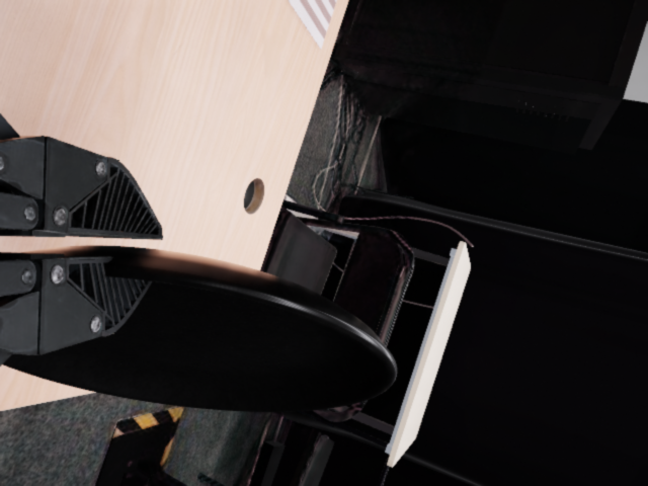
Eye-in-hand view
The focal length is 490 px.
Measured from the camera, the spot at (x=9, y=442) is one hundred eleven centimetres away.
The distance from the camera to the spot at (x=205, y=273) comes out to sixteen centimetres.
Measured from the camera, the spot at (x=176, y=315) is twenty-three centimetres away.
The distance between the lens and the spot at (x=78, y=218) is fourteen centimetres.
